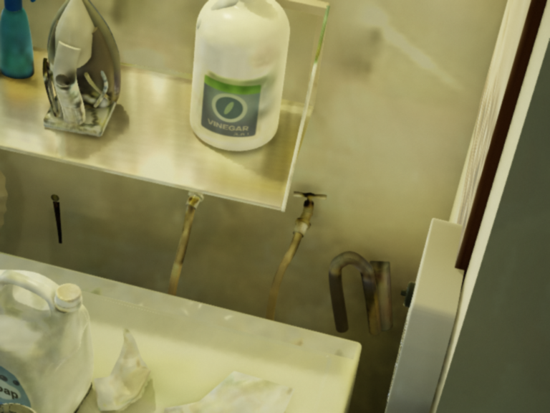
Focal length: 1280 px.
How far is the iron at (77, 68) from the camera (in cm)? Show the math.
Actual span ≈ 12.5 cm
Edge pixels: (42, 68), (120, 68)
Span in the image = 120 - 42 = 78 px
Depth = focal length * actual span / span in the image = 1280 * 12.5 / 78 = 205.1 cm
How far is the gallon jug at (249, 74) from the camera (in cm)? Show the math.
Actual span ≈ 14.6 cm
Edge pixels: (193, 71), (284, 77)
Span in the image = sqrt((284 - 193)^2 + (77 - 71)^2) = 91 px
Depth = focal length * actual span / span in the image = 1280 * 14.6 / 91 = 205.4 cm
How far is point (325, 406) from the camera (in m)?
2.068
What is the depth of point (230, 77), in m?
2.001
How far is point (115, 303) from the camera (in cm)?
220.1
